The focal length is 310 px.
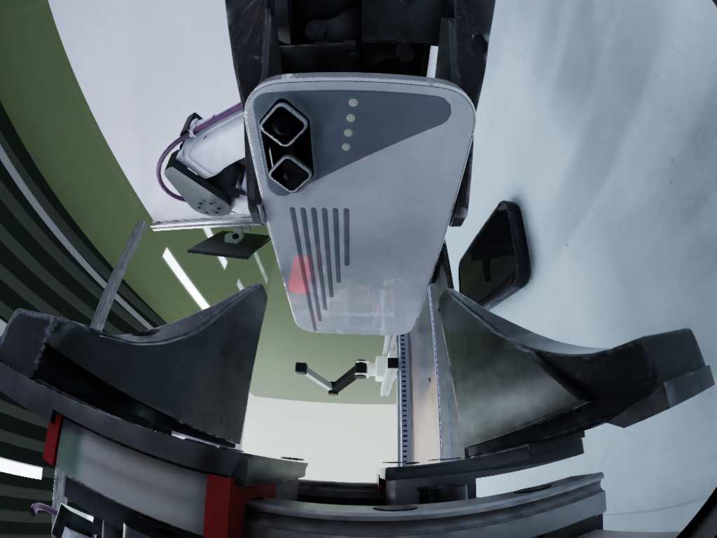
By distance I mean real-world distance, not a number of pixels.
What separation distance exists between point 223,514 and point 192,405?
0.219ft

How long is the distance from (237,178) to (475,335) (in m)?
0.405

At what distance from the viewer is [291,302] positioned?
0.528ft

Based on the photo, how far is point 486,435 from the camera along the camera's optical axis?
0.090 meters

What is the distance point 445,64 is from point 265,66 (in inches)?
2.96

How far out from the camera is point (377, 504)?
8.4 cm

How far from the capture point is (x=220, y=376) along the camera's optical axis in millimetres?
97

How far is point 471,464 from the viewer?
66 mm

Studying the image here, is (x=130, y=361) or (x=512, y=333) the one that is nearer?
(x=130, y=361)

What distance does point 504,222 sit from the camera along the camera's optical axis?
9.17 inches

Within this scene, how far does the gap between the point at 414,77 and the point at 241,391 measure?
0.430 feet

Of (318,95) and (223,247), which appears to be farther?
(223,247)

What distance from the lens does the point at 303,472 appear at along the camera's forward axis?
2.43 inches

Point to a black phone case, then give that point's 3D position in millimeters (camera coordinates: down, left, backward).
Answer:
(524, 265), at (-2, -123, -206)

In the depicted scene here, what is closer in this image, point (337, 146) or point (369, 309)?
point (337, 146)

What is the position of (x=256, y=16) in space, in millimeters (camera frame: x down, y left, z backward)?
(-105, 43, -94)

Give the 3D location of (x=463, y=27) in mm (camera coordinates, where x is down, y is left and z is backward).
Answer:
(-101, -44, -97)

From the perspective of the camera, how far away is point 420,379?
0.668m
